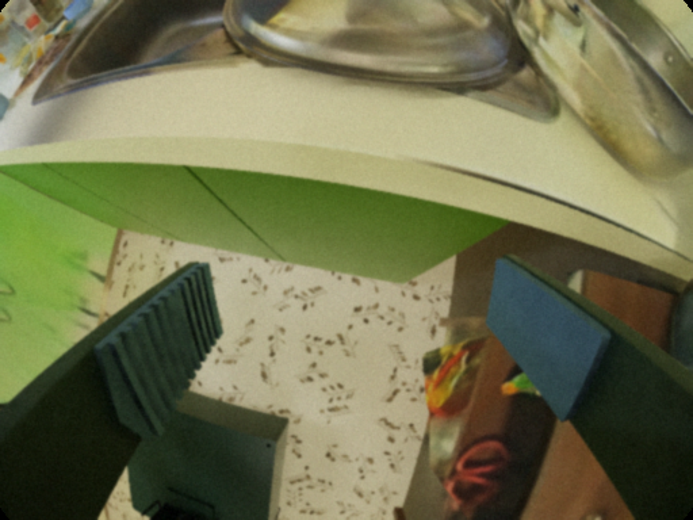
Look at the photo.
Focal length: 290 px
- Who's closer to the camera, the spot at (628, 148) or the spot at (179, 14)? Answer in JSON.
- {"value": "spot at (628, 148)"}
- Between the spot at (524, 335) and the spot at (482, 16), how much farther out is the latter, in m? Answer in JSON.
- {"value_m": 0.129}
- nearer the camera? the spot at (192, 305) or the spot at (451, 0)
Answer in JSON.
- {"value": "spot at (192, 305)"}
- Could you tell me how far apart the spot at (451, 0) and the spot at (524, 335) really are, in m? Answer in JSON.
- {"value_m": 0.285}
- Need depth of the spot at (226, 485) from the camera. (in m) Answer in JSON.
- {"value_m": 0.620}
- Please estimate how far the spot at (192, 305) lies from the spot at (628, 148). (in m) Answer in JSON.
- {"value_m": 0.341}
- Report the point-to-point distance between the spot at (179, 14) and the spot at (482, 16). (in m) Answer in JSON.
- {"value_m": 0.586}
